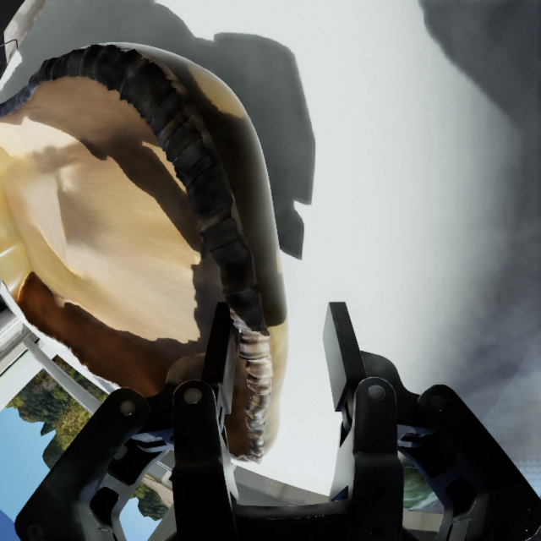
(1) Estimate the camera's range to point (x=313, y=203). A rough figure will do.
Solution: Maybe 4 inches.
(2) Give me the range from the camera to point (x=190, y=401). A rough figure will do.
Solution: Looks like 3 inches.
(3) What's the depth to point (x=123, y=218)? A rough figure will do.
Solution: 6 inches, roughly.
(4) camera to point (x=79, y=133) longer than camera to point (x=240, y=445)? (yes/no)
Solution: No
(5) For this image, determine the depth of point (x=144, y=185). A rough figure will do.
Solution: About 5 inches from the camera.
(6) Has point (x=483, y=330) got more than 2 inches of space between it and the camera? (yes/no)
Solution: Yes
